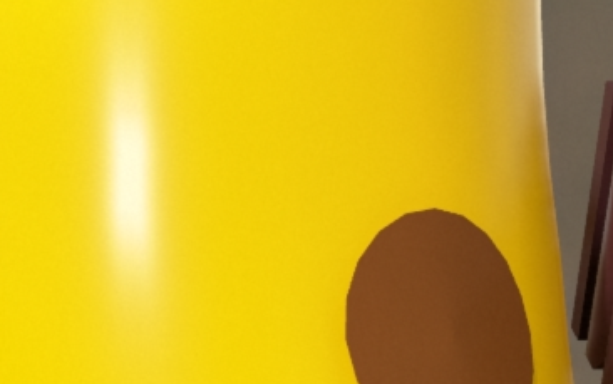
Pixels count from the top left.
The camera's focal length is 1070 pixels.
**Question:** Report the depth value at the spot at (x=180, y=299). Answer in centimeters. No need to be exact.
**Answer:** 5 centimeters

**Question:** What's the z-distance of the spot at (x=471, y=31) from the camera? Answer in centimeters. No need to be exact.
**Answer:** 6 centimeters

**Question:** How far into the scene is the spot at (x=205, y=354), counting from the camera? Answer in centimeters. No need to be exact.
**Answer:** 5 centimeters

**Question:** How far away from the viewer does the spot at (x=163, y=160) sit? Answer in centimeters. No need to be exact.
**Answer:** 5 centimeters

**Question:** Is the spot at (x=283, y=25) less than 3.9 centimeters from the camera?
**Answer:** no

